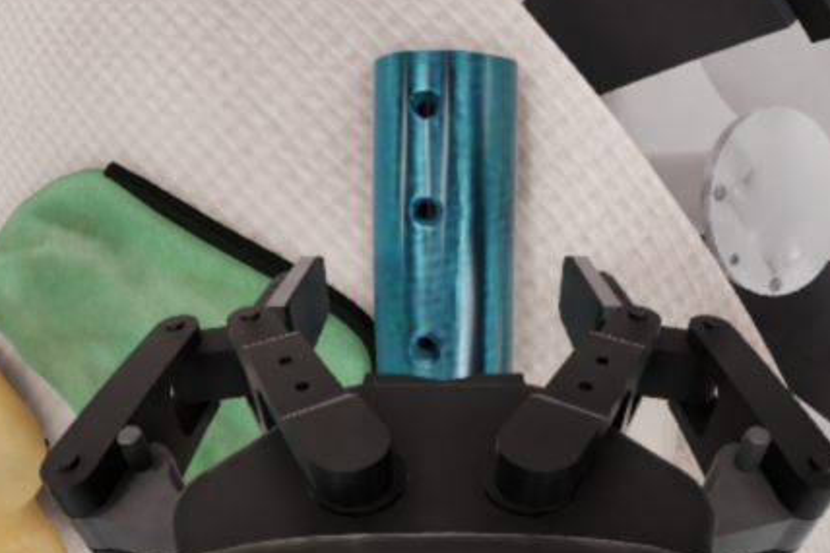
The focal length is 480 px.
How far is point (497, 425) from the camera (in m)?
0.076
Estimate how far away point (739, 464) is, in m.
0.068
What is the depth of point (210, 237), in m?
0.195
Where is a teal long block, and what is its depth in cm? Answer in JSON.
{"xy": [472, 243], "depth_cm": 17.8}
